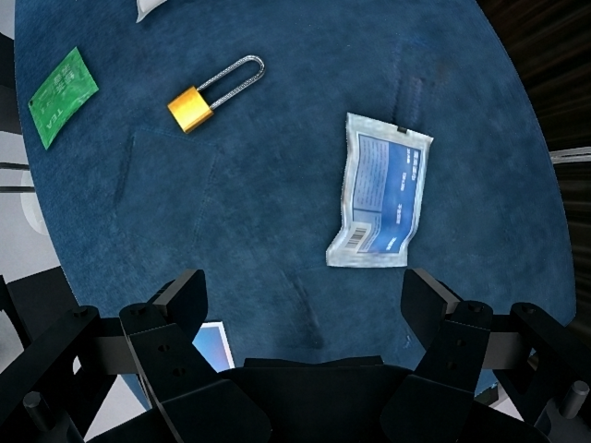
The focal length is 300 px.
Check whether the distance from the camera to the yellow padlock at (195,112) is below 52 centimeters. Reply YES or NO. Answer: YES
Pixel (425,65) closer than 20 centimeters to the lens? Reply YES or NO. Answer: NO
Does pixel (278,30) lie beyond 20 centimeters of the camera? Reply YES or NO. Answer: YES
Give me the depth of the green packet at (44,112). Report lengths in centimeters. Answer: ~24.7 centimeters
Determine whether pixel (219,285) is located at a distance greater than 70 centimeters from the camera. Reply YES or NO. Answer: NO
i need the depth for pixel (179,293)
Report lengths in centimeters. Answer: ~9.3 centimeters
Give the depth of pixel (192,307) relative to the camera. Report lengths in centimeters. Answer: ~10.3 centimeters
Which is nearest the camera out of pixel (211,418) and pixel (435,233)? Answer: pixel (211,418)
